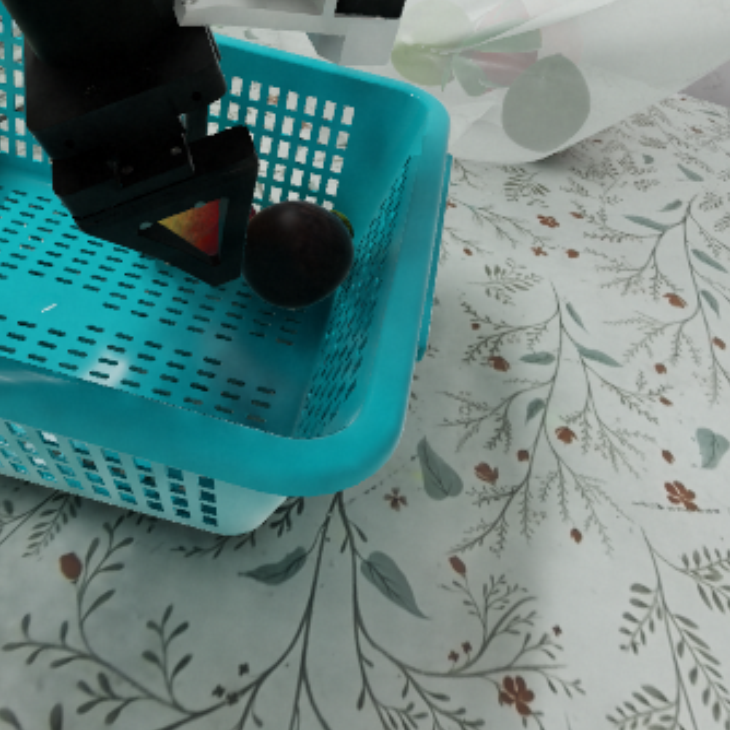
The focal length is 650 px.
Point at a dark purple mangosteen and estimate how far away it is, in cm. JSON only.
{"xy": [300, 263], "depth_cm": 32.3}
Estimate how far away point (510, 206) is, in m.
0.493
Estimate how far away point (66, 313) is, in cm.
32.6
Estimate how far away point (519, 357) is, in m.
0.371
